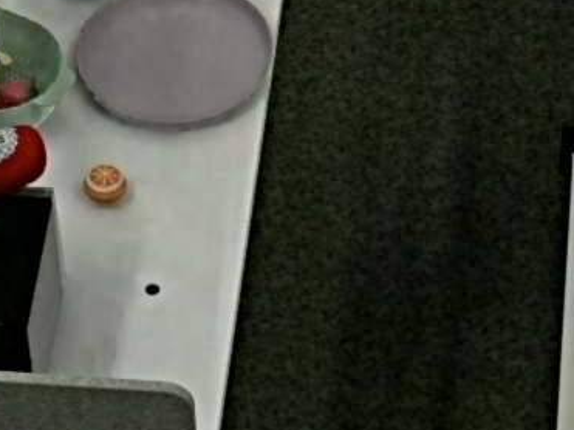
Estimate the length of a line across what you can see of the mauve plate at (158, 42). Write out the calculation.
True size: about 26.9 cm
Edges: (75, 53), (273, 53)
Size in pixels = 273 - 75 = 198 px
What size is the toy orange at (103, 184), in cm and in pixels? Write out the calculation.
True size: about 5.6 cm
Edges: (83, 184), (126, 184)
Size in pixels = 126 - 83 = 43 px
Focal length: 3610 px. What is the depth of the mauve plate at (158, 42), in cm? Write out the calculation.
Distance = focal length * true size / size in pixels = 3610 * 26.9 / 198 = 490.4 cm
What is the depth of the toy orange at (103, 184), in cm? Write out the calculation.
Distance = focal length * true size / size in pixels = 3610 * 5.6 / 43 = 470.1 cm
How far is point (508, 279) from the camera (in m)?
5.385
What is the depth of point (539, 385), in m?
5.255
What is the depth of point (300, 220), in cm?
548.5
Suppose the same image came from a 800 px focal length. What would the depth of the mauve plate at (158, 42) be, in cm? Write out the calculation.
Distance = focal length * true size / size in pixels = 800 * 26.9 / 198 = 108.7 cm
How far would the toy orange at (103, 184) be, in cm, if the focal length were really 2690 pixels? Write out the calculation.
Distance = focal length * true size / size in pixels = 2690 * 5.6 / 43 = 350.3 cm
